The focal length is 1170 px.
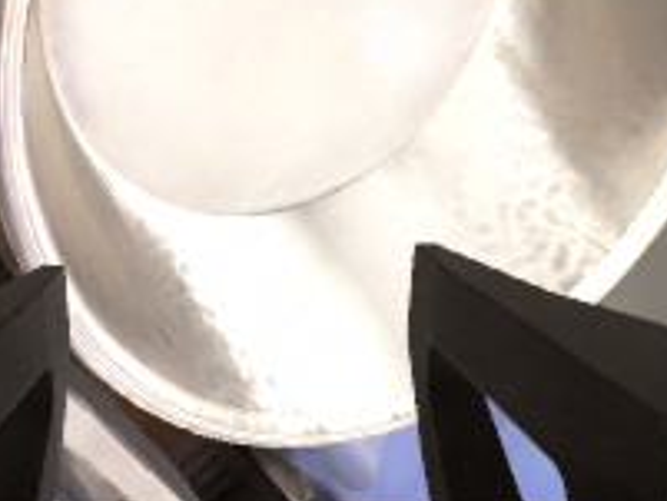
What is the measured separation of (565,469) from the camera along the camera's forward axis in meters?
0.092

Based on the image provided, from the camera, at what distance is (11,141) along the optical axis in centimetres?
17.8

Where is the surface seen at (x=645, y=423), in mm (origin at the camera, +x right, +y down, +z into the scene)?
(19, 11, 76)

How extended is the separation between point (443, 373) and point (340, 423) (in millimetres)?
115

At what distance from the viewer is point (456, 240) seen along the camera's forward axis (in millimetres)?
288

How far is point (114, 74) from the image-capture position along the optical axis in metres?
0.245

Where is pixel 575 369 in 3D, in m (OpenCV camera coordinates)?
(0.018, 0.009, 0.089)

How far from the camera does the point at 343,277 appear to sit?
280 mm

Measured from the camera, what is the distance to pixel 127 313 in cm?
22.3

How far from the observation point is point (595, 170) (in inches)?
11.19

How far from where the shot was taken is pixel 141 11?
0.242 metres

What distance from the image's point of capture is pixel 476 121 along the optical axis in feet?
0.975

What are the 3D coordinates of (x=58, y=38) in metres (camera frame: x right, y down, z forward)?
(-0.056, -0.043, 0.234)
